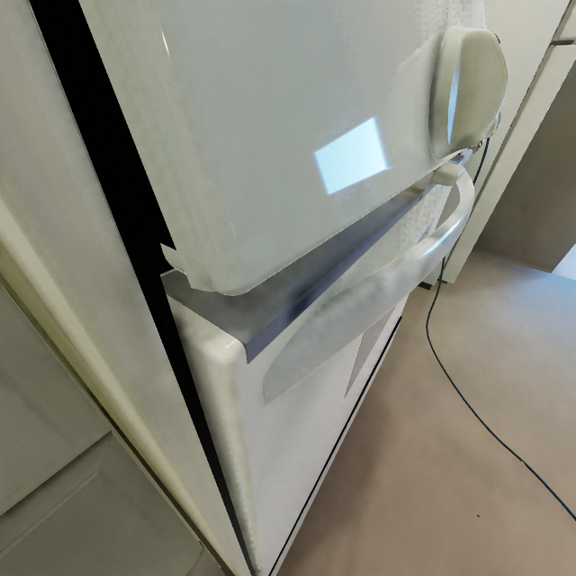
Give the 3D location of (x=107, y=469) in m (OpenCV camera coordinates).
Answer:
(-0.090, 0.090, 0.119)

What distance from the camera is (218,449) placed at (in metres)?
0.107

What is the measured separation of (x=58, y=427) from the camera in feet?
0.301

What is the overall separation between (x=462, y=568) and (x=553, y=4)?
171.3 cm

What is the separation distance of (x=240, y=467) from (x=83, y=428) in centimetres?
6.9

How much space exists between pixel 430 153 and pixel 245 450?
0.552 feet

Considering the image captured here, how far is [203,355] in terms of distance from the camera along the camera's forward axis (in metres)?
0.063

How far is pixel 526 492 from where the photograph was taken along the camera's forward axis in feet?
2.255

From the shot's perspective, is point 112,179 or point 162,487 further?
point 162,487

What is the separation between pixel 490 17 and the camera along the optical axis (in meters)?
0.904

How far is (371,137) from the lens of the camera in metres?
0.065

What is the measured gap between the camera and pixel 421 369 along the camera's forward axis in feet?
3.320

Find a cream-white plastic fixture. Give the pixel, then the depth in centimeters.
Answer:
(472, 76), 11.3 centimeters

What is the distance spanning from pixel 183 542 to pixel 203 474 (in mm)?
224

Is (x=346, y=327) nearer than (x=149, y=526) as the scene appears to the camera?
Yes

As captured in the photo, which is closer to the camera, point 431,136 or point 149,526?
point 431,136

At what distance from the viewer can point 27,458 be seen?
0.282ft

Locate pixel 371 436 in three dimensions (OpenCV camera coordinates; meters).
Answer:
(0.272, 0.486, 0.784)
